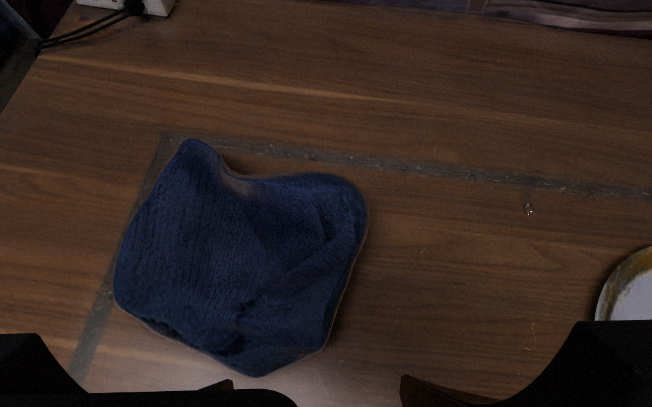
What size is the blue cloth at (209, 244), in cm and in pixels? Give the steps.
Actual size ≈ 21.8 cm
Edge pixels: (133, 216), (343, 294)
Size in the image = sqrt((343 - 133)^2 + (294 - 216)^2) = 224 px
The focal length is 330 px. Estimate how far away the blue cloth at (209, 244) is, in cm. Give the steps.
Depth = focal length * actual size / size in the image = 330 * 21.8 / 224 = 32.1 cm
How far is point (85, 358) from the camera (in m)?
0.322
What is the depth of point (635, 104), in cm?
45.7
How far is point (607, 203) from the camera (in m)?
0.399
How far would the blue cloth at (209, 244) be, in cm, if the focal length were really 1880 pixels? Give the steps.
Depth = focal length * actual size / size in the image = 1880 * 21.8 / 224 = 183.0 cm
